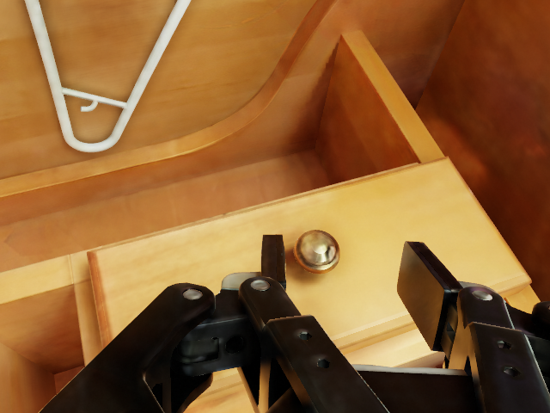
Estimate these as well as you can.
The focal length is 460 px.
How far do you reckon the white clothes hanger at pixel (51,74) is from pixel (192,326)?
Answer: 26.0 cm
How far from the camera would you say the white clothes hanger at pixel (51,74) is?
Answer: 30.4 cm
Which is the far one, pixel (363,20) or pixel (18,332)?
Answer: pixel (363,20)
Could you figure out which of pixel (280,103) and pixel (192,326) is farther away?
Answer: pixel (280,103)
depth of pixel (229,88)
Answer: 38.1 cm
Depth reading at pixel (89,72)?
Answer: 32.1 cm
Estimate how far from the lens pixel (128,250) is.
Answer: 22.3 cm
For the log: distance between pixel (280,103) and pixel (128,250)?
Answer: 21.3 cm
